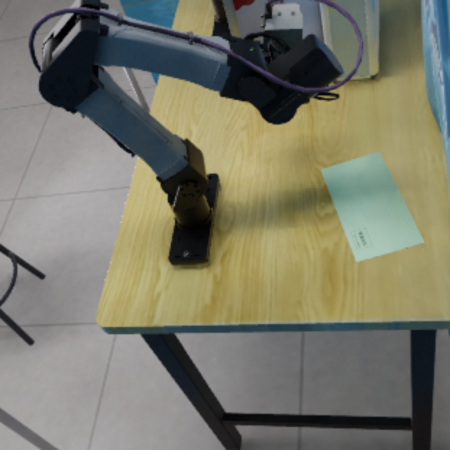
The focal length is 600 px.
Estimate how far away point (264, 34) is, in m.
0.88
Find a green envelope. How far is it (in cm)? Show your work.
Location: (353, 181)
Endpoints: (340, 218), (400, 195)
Apparent size = √((400 − 340)² + (218 − 195)²) = 64 px
Actual size ≈ 10.7 cm
Depth = focal length × actual size ÷ apparent size = 600 × 10.7 ÷ 64 = 100.3 cm
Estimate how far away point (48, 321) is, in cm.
202.0
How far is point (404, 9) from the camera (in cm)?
129.2
